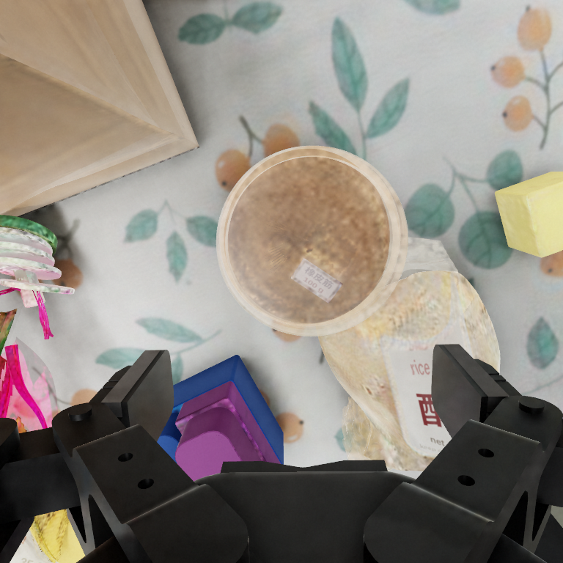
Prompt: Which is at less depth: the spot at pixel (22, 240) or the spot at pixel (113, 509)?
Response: the spot at pixel (113, 509)

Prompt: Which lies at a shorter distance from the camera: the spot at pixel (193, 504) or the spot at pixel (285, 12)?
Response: the spot at pixel (193, 504)

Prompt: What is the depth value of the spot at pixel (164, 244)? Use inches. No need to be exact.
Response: ~10 inches

